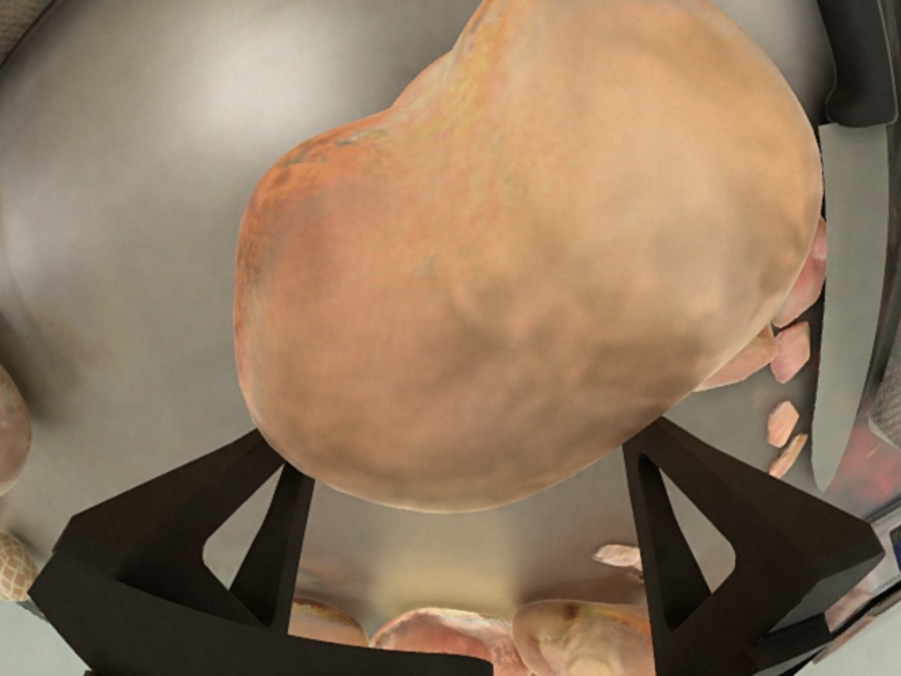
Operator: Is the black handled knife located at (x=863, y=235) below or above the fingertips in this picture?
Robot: Above.
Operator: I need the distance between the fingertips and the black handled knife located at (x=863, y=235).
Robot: 7.6 in.
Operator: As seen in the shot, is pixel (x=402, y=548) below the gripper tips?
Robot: Yes.
